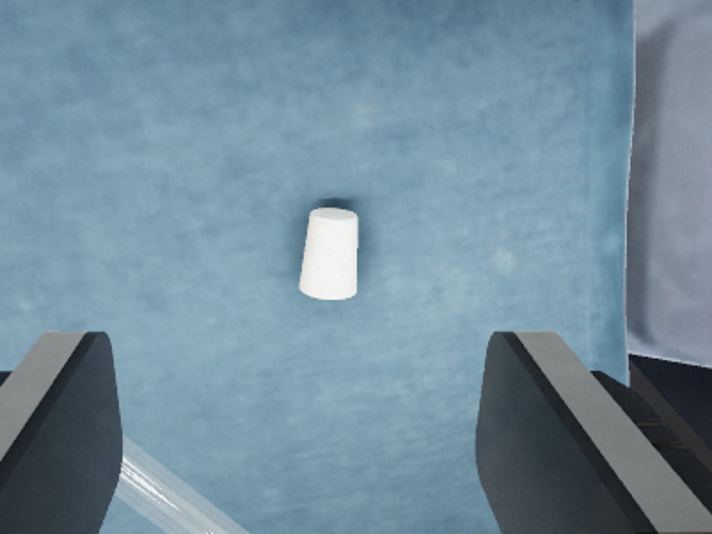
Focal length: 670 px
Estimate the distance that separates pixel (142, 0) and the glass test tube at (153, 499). 17.9 centimetres
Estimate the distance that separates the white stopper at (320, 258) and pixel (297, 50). 6.5 centimetres
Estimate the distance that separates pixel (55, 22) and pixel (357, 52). 9.2 centimetres
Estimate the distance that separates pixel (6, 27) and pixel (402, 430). 20.1 centimetres
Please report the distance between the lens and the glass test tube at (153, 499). 25.2 centimetres
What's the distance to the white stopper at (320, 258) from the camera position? 22.1 centimetres
